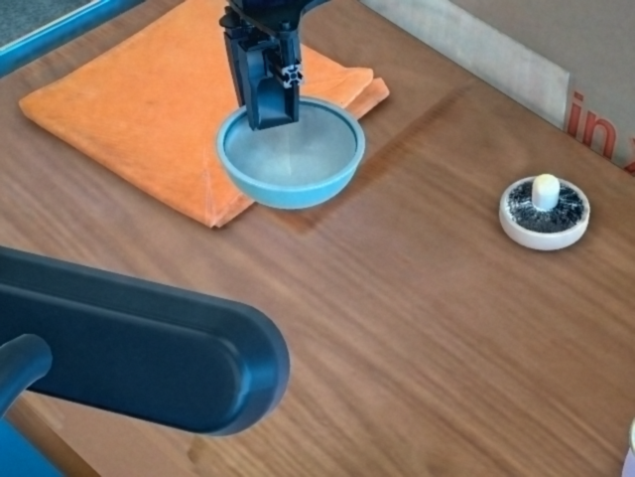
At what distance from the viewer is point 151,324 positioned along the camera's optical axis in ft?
1.22

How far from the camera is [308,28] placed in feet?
3.36

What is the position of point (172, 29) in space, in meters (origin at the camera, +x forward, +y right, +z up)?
(1.013, -0.085, 0.121)

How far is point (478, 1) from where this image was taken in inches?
37.80

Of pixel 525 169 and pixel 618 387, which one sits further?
pixel 525 169

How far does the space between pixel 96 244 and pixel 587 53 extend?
275 millimetres

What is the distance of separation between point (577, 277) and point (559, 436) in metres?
0.10

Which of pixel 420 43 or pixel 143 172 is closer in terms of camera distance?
pixel 143 172

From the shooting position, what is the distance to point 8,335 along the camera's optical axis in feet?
1.25

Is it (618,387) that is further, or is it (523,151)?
(523,151)

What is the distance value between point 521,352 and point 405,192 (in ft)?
0.41

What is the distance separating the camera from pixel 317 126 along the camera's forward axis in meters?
0.86

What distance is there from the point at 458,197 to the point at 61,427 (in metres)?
0.25

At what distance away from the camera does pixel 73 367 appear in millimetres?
378

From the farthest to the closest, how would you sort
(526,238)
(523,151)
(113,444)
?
(523,151) → (526,238) → (113,444)

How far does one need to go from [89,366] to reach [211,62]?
0.63 m

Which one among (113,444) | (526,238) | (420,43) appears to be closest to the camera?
(113,444)

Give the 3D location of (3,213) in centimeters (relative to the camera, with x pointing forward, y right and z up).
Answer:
(91.5, -16.5, 1.3)

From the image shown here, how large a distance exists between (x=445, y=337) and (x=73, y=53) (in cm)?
30.4

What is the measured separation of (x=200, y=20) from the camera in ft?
3.34

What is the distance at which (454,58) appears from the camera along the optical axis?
3.279ft

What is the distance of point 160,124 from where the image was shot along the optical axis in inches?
37.46

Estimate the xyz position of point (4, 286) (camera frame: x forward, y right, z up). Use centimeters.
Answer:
(38.2, -6.9, -1.1)
